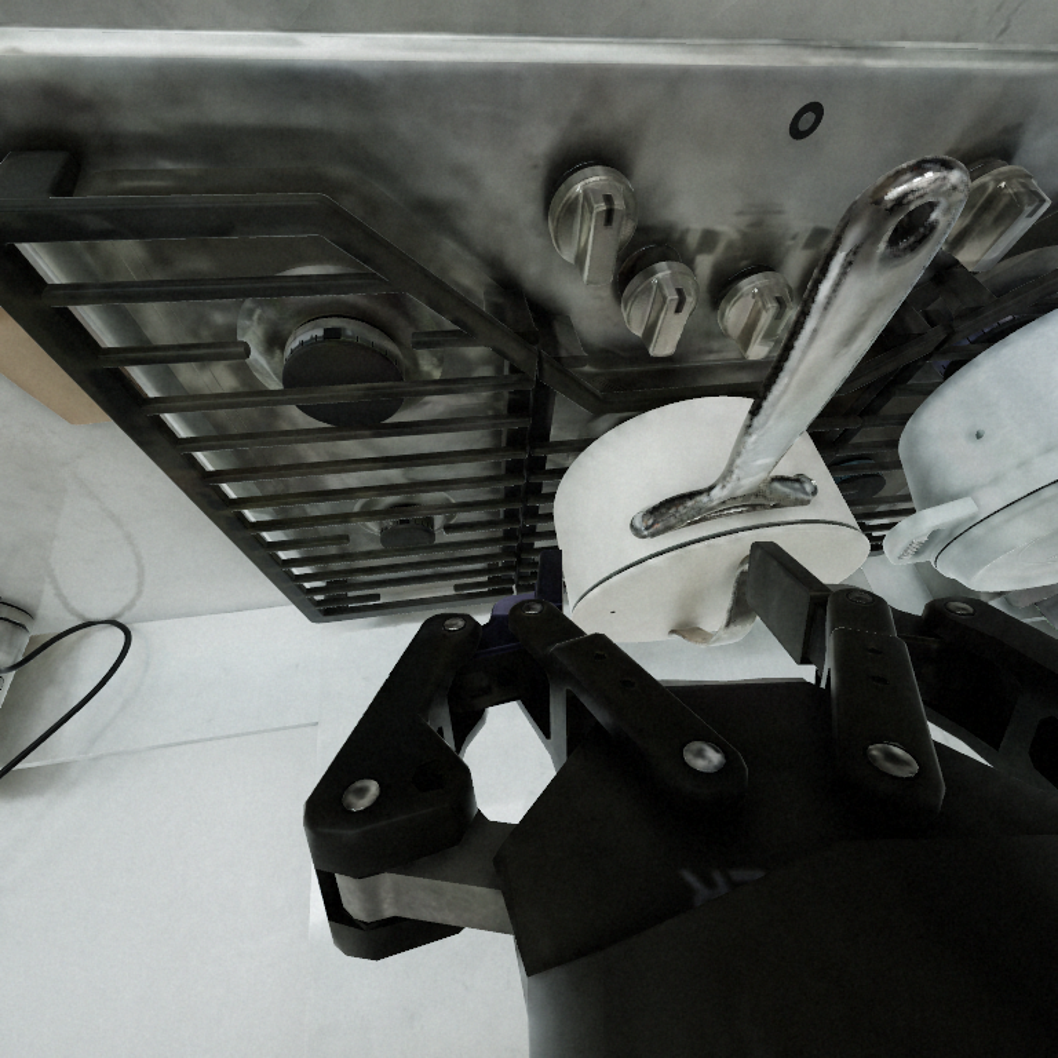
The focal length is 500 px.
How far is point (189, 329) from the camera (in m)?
0.304
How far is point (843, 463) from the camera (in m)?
0.561
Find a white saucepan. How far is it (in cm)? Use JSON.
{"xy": [692, 471], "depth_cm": 29.2}
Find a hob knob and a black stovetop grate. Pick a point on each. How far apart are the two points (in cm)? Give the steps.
Hob knob: at (755, 331), depth ≈ 30.6 cm
Black stovetop grate: at (25, 183), depth ≈ 19.6 cm
Gap across the image ≈ 33.3 cm
Depth gap = 30.6 − 19.6 = 11.0 cm
Total distance = √(gap across the image² + depth gap²) = √(33.3² + 11.0²) = 35.1 cm
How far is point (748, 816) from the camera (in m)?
0.069
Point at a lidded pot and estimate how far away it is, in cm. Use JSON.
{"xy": [970, 459], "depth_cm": 33.3}
